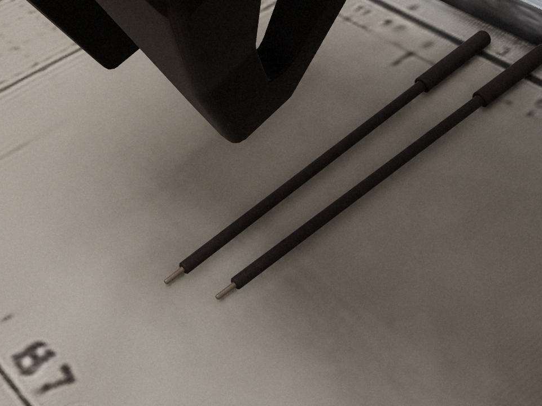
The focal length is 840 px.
Input: Under 310 mm from the camera, the thin black rod at [483, 95]?
Output: Yep.
Input: Under 300 mm from the camera, pixel [126, 323]?
Output: Yep.
Input: Under 300 mm from the camera, pixel [538, 158]?
Output: Yep.
Input: Under 200 mm from the camera, pixel [27, 254]?
Output: Yep.
Input: Under 90 mm from the camera, pixel [151, 106]?
Output: Nope.
